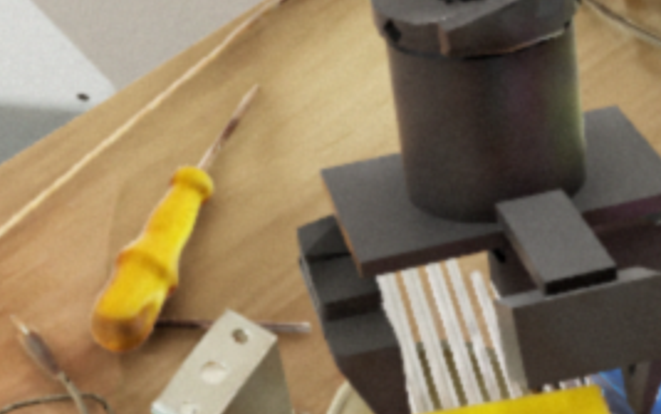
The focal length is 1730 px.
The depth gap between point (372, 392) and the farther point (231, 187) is 21.4 cm.
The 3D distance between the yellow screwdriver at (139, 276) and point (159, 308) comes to 1.6 cm.
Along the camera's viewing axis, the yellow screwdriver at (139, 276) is 68.8 cm out.
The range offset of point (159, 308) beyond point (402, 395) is 15.8 cm.
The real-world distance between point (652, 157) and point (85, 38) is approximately 139.7 cm.
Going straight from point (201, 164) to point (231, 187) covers 1.6 cm.
